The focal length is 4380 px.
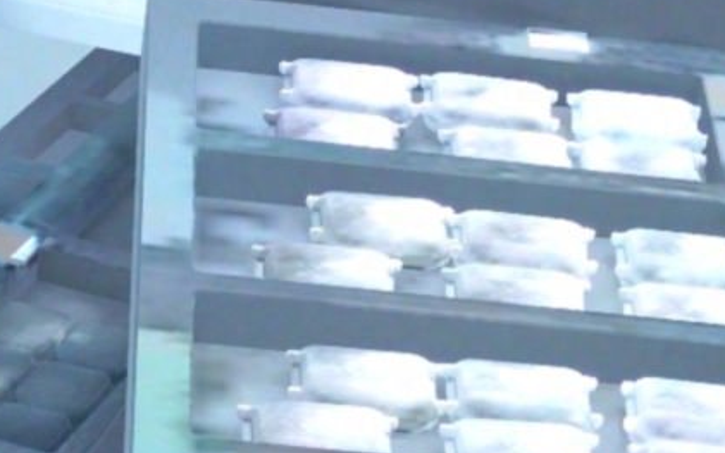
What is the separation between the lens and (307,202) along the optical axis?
1.466 m

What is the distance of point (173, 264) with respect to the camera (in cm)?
139.2

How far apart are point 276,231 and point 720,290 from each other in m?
0.149

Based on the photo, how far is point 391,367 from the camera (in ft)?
4.485

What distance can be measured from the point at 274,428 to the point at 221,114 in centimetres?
23.4

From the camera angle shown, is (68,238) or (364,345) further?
(68,238)

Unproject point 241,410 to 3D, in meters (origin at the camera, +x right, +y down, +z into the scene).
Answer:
(-0.037, 0.056, 1.337)

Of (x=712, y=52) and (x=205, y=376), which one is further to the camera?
(x=712, y=52)

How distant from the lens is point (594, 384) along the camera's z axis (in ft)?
4.528

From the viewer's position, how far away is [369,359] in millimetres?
1370

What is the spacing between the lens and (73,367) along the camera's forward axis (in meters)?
2.041

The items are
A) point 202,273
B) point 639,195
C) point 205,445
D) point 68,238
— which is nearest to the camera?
point 205,445

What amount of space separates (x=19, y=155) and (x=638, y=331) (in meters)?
1.277

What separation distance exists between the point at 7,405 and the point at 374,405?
0.676 metres

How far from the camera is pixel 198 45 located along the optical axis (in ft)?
5.125

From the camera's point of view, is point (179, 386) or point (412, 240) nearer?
point (179, 386)

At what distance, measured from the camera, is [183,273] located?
138.8 centimetres

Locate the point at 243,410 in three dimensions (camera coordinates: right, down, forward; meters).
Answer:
(-0.036, 0.056, 1.337)

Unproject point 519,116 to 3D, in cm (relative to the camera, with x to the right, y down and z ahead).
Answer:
(5.5, -3.9, 153.9)

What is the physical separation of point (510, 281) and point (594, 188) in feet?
0.222

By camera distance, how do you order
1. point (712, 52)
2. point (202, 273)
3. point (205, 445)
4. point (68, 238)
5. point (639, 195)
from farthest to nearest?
1. point (68, 238)
2. point (712, 52)
3. point (639, 195)
4. point (202, 273)
5. point (205, 445)

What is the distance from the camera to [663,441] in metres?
1.348

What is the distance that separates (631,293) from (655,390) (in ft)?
0.218
